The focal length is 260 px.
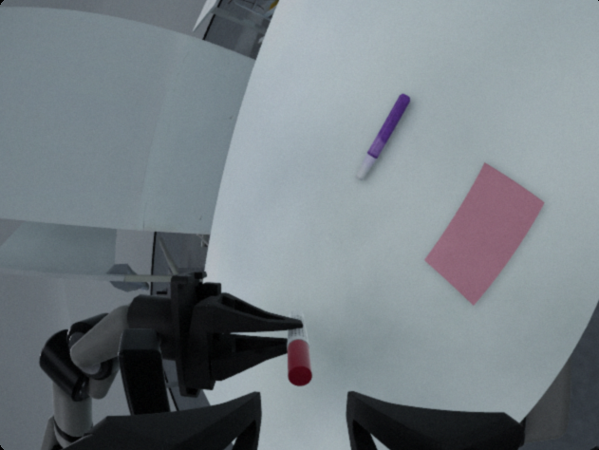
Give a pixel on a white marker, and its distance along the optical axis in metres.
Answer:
(302,336), 0.179 metres

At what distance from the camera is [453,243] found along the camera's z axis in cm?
23.2

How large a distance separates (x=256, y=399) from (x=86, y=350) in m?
0.173

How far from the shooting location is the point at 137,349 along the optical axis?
9.6 centimetres

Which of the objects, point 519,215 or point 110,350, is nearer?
point 110,350

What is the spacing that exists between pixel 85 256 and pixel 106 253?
16.7cm

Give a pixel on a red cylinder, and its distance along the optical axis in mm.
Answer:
[298,359], 137 mm

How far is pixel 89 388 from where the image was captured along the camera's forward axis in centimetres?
15.8

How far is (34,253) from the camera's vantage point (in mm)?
980

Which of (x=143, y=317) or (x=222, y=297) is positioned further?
(x=222, y=297)

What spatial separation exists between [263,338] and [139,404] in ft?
0.452

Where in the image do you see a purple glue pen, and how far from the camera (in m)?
(398, 112), 0.278 m

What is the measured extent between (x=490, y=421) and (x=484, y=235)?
0.231 meters

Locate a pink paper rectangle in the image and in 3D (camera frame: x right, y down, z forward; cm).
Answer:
(489, 226), at (18.5, 0.1, 20.3)

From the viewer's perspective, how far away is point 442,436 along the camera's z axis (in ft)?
0.097

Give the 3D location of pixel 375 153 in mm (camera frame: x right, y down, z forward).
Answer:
(95, -90, 304)

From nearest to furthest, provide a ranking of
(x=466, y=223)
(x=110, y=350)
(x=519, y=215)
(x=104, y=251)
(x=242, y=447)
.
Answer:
(x=242, y=447), (x=110, y=350), (x=519, y=215), (x=466, y=223), (x=104, y=251)

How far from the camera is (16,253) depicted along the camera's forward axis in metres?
0.881

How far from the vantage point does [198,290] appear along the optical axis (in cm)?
21.3

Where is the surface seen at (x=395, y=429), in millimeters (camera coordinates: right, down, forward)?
(22, 48, 44)

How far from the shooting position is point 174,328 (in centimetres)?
16.4
